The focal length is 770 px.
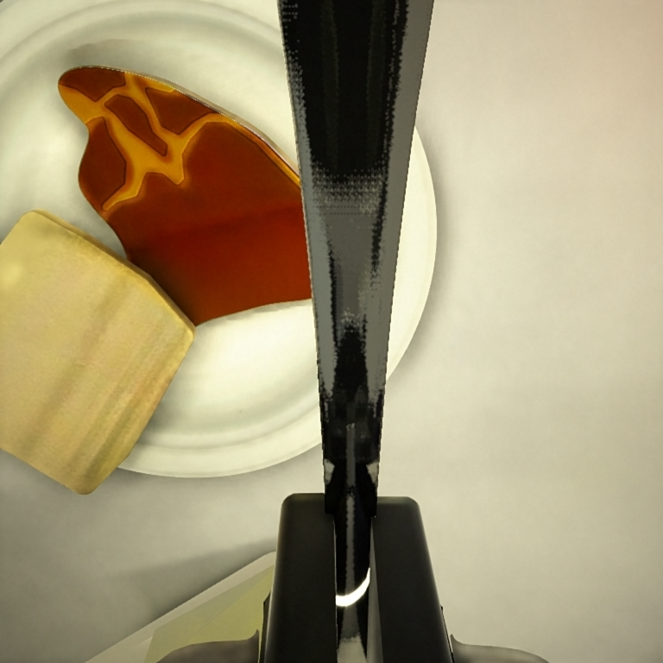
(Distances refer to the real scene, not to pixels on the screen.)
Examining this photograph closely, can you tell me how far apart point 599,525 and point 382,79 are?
225mm

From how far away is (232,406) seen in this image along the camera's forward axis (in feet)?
0.821

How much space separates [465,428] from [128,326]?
0.114 m

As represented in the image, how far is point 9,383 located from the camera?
9.01 inches

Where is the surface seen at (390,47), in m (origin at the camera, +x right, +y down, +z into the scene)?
(0.006, -0.031, 0.084)

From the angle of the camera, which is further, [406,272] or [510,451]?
[510,451]

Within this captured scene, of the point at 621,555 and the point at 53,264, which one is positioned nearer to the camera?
the point at 53,264

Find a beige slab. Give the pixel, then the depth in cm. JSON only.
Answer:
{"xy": [102, 372], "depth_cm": 22.9}

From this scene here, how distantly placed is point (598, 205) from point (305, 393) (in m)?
0.107

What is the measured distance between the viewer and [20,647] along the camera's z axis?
0.934 ft

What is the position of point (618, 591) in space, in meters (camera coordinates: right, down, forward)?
(0.103, 0.093, 0.277)

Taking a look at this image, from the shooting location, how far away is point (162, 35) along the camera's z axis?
0.709ft

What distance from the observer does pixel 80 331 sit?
0.225 meters

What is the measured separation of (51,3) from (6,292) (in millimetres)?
79

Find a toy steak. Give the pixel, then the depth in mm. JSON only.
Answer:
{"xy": [205, 211], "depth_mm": 222}

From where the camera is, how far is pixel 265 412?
246mm

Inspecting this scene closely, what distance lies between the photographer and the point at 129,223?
0.223 metres

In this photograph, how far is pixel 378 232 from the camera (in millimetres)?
89

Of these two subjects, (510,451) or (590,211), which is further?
(510,451)
